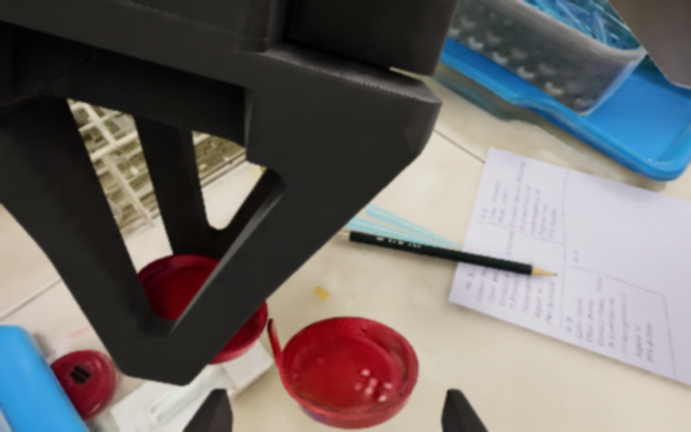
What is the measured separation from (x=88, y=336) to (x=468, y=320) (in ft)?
0.737

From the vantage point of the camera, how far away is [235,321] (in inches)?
3.21

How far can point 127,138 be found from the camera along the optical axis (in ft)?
0.816

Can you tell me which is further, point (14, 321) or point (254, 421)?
point (14, 321)

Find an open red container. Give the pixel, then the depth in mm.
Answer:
[352,355], 129 mm

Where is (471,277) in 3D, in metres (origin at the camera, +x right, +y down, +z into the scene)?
(0.079, 0.039, 0.281)

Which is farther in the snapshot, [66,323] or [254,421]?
[66,323]

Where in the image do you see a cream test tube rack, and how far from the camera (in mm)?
(109, 165), 249 mm

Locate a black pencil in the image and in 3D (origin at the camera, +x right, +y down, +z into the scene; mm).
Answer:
(491, 262), at (92, 29, 282)

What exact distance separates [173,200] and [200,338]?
0.046 m

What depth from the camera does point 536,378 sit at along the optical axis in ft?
0.819

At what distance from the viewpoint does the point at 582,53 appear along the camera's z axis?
1.011 ft

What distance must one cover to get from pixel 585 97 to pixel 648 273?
0.132 metres

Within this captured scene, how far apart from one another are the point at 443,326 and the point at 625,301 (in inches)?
4.49

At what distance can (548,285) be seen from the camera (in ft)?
0.918

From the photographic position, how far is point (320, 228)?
2.49 inches

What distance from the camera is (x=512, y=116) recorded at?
36.8 cm

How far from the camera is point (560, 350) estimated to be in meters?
0.259

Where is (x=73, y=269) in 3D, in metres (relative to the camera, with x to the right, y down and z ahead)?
(-0.046, 0.009, 0.075)
